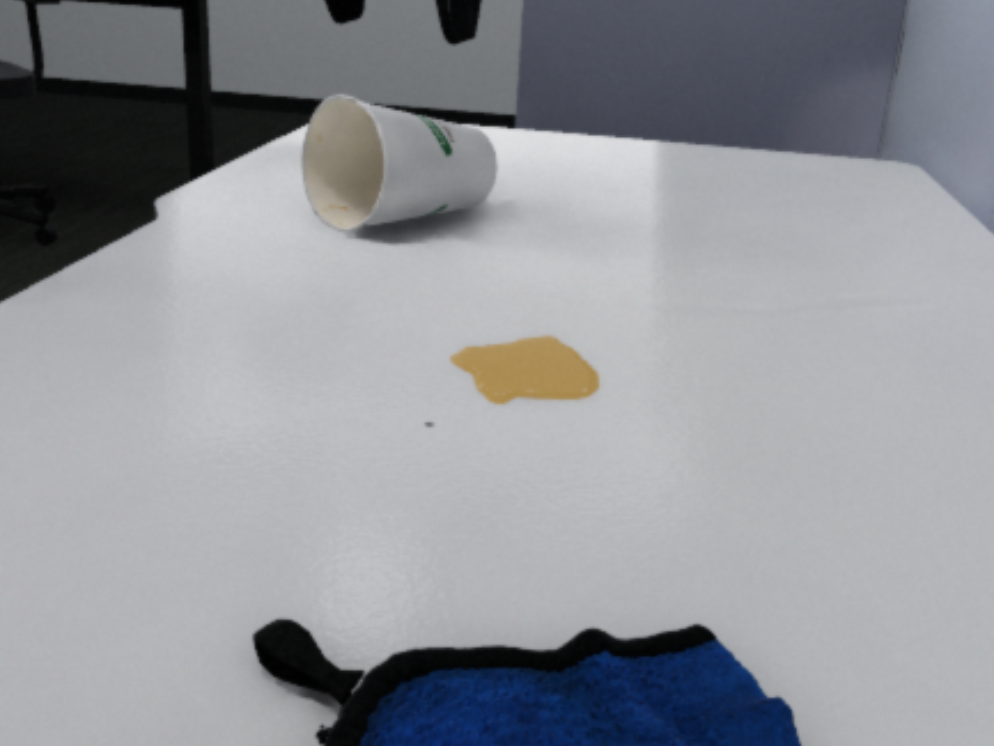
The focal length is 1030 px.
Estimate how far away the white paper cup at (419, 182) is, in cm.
71.9
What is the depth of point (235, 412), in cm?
41.9
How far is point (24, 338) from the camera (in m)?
0.478
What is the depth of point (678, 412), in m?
0.443
